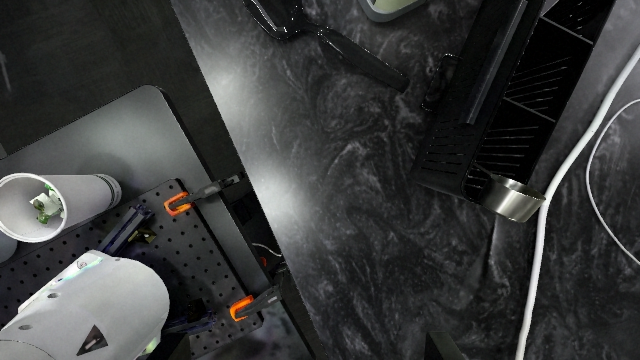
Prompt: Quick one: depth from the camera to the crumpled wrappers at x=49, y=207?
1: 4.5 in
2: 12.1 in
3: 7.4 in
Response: 2

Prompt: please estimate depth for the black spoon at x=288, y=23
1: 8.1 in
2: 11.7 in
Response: 2

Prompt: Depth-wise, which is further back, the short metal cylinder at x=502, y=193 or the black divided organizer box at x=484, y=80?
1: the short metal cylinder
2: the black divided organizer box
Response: 2

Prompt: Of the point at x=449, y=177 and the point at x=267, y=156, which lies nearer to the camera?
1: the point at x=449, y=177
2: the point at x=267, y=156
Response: 1

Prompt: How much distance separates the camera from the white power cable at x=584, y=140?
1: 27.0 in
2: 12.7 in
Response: 2

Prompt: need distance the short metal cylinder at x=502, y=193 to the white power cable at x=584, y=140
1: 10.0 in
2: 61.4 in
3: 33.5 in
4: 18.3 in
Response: 1

